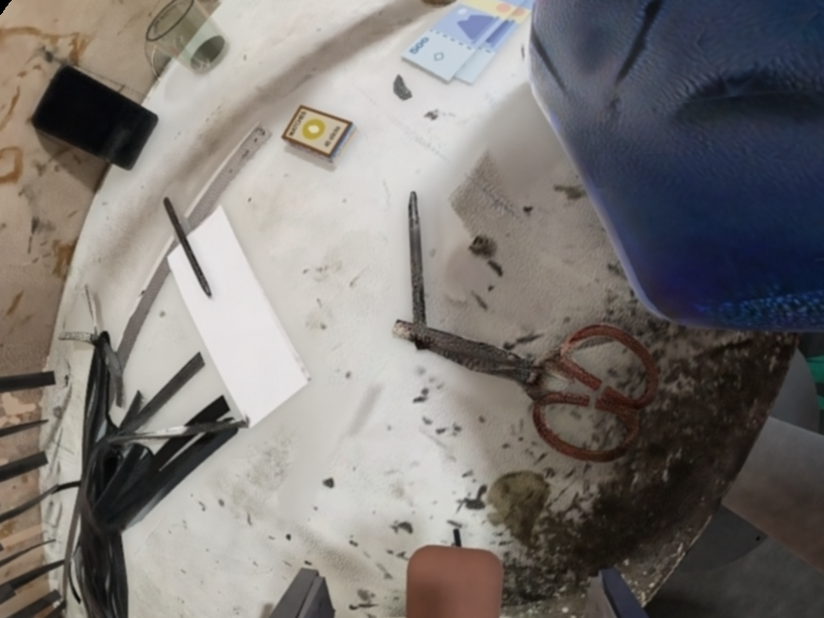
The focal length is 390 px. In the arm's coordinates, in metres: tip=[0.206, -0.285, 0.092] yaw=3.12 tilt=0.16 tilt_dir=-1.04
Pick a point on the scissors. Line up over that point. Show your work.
Scissors: pixel (490, 358)
Going straight down, the gripper lands at: (463, 574)
Offset right in the image ~ 0.004 m
Offset up in the image ~ 0.049 m
Image right, in the arm's axes = (cos(yaw), sin(yaw)) = (cos(3.12), sin(3.12)) = (-1.000, 0.022)
Image up, in the arm's axes = (-sin(yaw), cos(yaw)) = (-0.022, -1.000)
Move = offset right * image right + offset up * image up = 0.004 * (-1.000, 0.022) + 0.049 * (-0.022, -1.000) = (-0.005, -0.049) m
New position = tip + move = (0.206, -0.285) + (-0.005, -0.049) = (0.201, -0.334) m
Length of the move = sqrt((-0.005)**2 + (-0.049)**2) = 0.049 m
Lined up before moving (within 0.02 m)? 0.049 >= 0.02, so no
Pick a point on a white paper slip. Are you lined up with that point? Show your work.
White paper slip: pixel (239, 343)
Going straight down, the gripper lands at: (463, 574)
Offset right in the image ~ -0.202 m
Offset up in the image ~ 0.059 m
Image right, in the arm's axes = (cos(yaw), sin(yaw)) = (cos(3.12), sin(3.12)) = (-1.000, 0.022)
Image up, in the arm's axes = (-sin(yaw), cos(yaw)) = (-0.022, -1.000)
Move = offset right * image right + offset up * image up = -0.202 * (-1.000, 0.022) + 0.059 * (-0.022, -1.000) = (0.201, -0.063) m
New position = tip + move = (0.206, -0.285) + (0.201, -0.063) = (0.407, -0.348) m
Length of the move = sqrt(0.201**2 + (-0.063)**2) = 0.211 m
Lined up (within 0.02 m)? 0.211 >= 0.02, so no
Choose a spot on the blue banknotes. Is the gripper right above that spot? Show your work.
Blue banknotes: pixel (483, 10)
Going straight down, the gripper lands at: (463, 574)
Offset right in the image ~ 0.003 m
Offset up in the image ~ 0.366 m
Image right, in the arm's axes = (cos(yaw), sin(yaw)) = (cos(3.12), sin(3.12)) = (-1.000, 0.022)
Image up, in the arm's axes = (-sin(yaw), cos(yaw)) = (-0.022, -1.000)
Move = offset right * image right + offset up * image up = 0.003 * (-1.000, 0.022) + 0.366 * (-0.022, -1.000) = (-0.011, -0.366) m
New position = tip + move = (0.206, -0.285) + (-0.011, -0.366) = (0.195, -0.651) m
Length of the move = sqrt((-0.011)**2 + (-0.366)**2) = 0.366 m
Lined up (within 0.02 m)? 0.366 >= 0.02, so no
